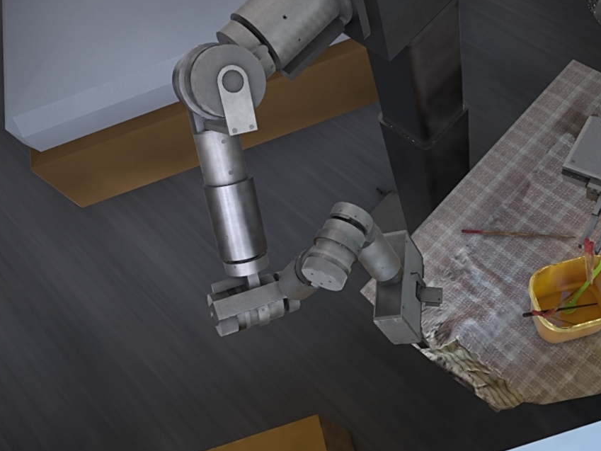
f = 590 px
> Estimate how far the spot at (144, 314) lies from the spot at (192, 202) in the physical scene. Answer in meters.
0.46
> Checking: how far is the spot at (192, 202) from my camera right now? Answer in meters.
2.35
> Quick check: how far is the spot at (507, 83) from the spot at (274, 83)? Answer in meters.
0.88
